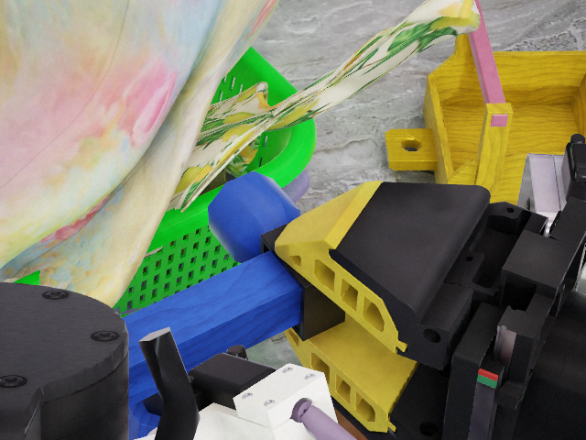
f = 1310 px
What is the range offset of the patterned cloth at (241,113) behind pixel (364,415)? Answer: 19 cm.
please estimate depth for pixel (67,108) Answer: 60 cm.
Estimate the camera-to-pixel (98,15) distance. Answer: 58 cm.
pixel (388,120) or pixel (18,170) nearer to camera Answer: Pixel (18,170).
